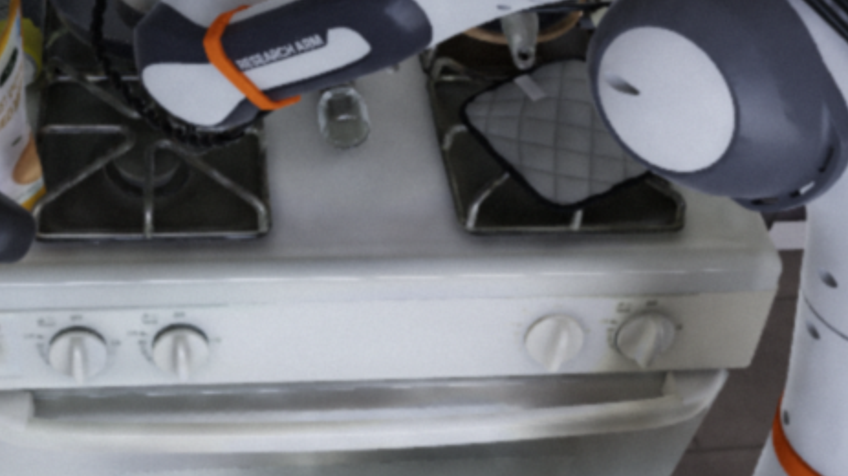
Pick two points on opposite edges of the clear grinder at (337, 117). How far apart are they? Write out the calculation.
Actual span ~ 4.4 cm
Endpoints: (320, 122), (365, 110)
Apparent span = sqrt((365 - 320)**2 + (122 - 110)**2) = 47 px
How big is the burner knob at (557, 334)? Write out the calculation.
Actual span ~ 5.5 cm
Endpoints: (534, 358), (574, 318)
Apparent span = sqrt((574 - 534)**2 + (358 - 318)**2) = 57 px
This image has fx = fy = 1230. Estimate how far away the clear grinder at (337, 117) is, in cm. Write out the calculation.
Distance = focal length * actual span / apparent span = 1230 * 4.4 / 47 = 115.1 cm
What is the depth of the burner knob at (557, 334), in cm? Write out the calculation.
Distance = focal length * actual span / apparent span = 1230 * 5.5 / 57 = 118.7 cm
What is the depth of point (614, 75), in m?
0.542
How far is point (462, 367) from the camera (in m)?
1.150
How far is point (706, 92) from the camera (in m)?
0.506
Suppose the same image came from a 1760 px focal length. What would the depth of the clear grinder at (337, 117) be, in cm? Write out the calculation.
Distance = focal length * actual span / apparent span = 1760 * 4.4 / 47 = 164.8 cm
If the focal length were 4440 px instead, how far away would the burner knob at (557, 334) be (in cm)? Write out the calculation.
Distance = focal length * actual span / apparent span = 4440 * 5.5 / 57 = 428.4 cm
